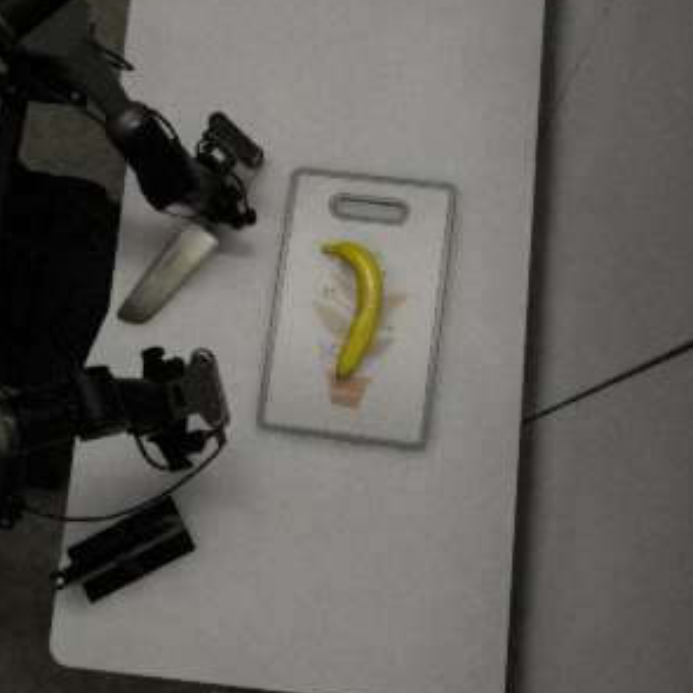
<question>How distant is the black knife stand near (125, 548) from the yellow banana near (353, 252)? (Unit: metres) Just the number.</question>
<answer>0.48</answer>
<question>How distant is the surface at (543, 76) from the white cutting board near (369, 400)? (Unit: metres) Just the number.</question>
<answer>0.59</answer>
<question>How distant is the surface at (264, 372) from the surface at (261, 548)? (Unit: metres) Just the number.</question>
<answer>0.23</answer>
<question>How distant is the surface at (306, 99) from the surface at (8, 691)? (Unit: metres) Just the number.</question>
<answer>1.38</answer>
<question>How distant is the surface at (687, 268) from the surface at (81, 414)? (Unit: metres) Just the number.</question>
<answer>0.56</answer>
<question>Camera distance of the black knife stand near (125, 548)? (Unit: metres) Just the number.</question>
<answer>1.21</answer>
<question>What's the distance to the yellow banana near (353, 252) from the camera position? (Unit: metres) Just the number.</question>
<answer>1.29</answer>
